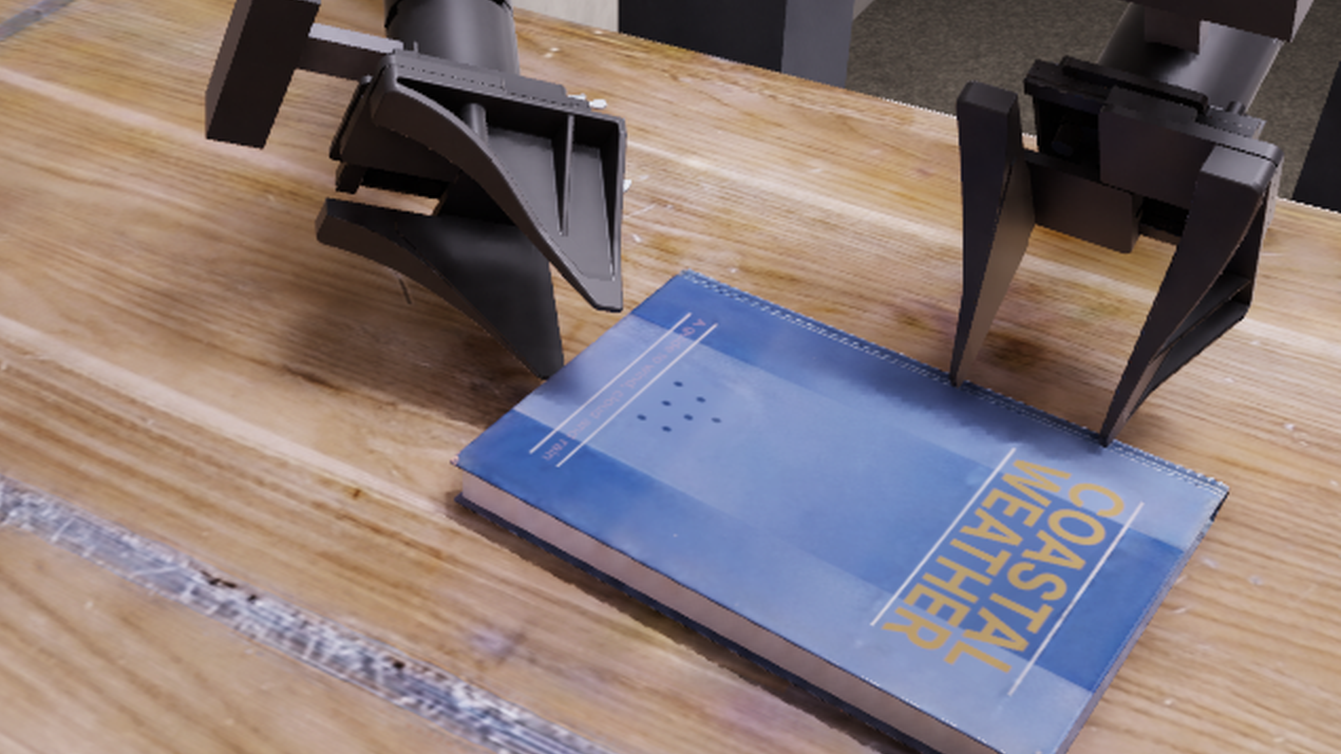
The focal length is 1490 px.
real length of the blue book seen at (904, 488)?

24.4 centimetres

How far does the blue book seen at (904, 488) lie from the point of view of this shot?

56.0 centimetres

